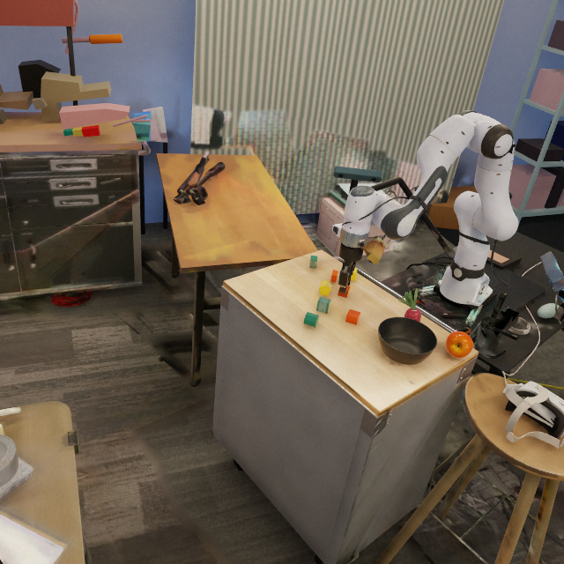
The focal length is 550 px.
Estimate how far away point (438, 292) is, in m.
2.146
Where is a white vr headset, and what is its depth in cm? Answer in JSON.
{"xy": [533, 407], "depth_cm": 157.9}
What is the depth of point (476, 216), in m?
1.914
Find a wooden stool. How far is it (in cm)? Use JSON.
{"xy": [541, 455], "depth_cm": 150.2}
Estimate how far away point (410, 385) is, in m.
1.510
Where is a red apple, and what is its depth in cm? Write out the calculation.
Location: (463, 341)
Edges: (459, 331), (459, 357)
Apparent size = 357 − 331 = 26 px
True size ≈ 7.6 cm
Distance = focal length × true size ÷ apparent size = 550 × 7.6 ÷ 26 = 160.8 cm
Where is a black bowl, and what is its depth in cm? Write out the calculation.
Location: (396, 345)
Edges: (378, 341), (436, 341)
Apparent size = 436 − 378 = 58 px
True size ≈ 17.4 cm
Distance = focal length × true size ÷ apparent size = 550 × 17.4 ÷ 58 = 165.0 cm
